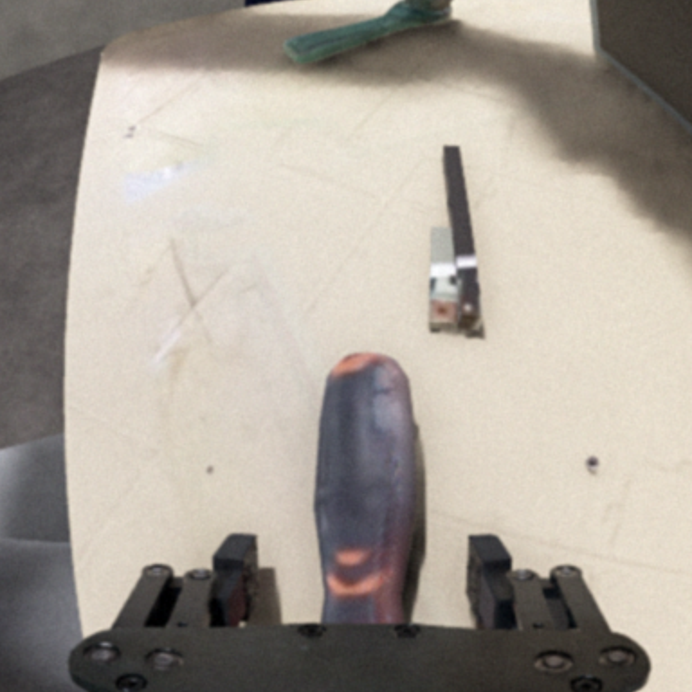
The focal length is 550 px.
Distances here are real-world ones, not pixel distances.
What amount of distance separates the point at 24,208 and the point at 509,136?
1.290m

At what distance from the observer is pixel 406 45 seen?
0.322 m

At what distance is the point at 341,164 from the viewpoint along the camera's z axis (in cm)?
25.0

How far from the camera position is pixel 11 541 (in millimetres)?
391

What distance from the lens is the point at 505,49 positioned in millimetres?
320

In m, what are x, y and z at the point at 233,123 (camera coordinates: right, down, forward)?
(-0.062, -0.119, 0.274)

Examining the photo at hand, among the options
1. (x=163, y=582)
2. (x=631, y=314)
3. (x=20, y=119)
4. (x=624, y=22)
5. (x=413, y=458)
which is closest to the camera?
(x=163, y=582)

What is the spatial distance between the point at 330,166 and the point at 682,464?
0.649 feet

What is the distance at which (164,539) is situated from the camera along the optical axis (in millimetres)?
156

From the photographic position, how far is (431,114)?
0.898ft

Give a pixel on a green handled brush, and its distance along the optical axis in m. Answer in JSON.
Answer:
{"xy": [310, 49], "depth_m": 0.297}

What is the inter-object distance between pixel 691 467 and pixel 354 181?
186 millimetres

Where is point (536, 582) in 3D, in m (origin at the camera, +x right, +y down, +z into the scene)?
(0.040, 0.053, 0.108)

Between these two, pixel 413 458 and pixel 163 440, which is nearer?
pixel 413 458

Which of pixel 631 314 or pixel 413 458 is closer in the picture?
pixel 413 458

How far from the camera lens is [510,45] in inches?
12.73

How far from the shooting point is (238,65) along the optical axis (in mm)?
313

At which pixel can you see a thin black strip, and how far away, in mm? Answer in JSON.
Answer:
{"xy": [455, 307], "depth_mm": 196}

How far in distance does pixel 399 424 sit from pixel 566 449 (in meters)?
0.062
